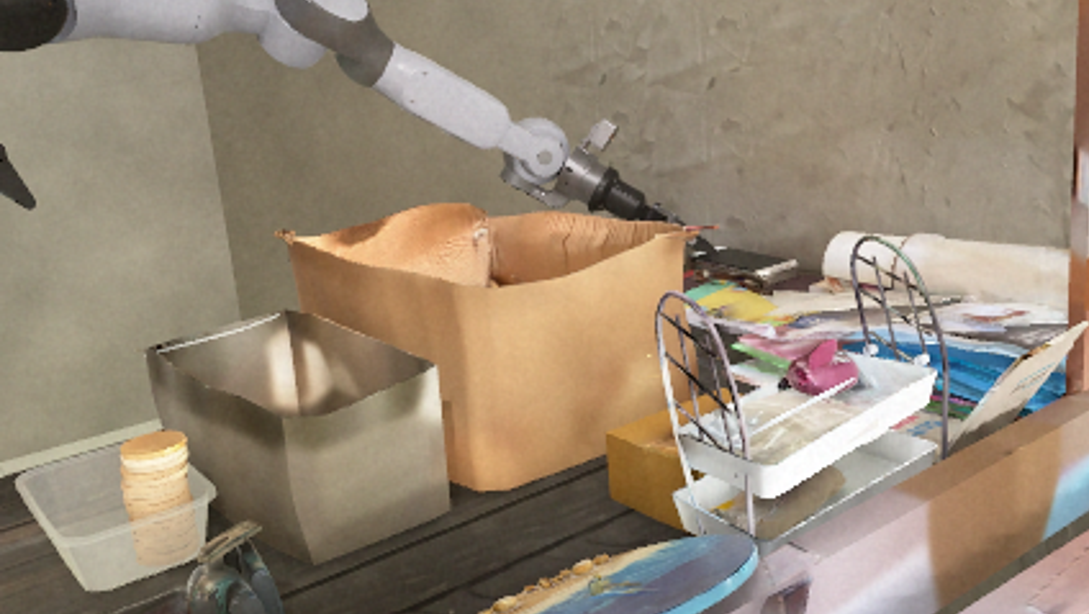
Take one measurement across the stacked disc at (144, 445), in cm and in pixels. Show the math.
Physical span ~ 5.0 cm
Endpoints: (121, 445), (184, 445)
Span in pixels = 184 - 121 = 63 px
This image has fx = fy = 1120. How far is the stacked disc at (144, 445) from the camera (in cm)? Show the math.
Distance = focal length * physical span / span in pixels = 1120 * 5.0 / 63 = 88.9 cm
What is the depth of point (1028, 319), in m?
1.102
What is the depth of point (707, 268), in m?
1.567
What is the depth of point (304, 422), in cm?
83.2
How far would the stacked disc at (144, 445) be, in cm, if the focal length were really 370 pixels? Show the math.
Distance = focal length * physical span / span in pixels = 370 * 5.0 / 63 = 29.4 cm
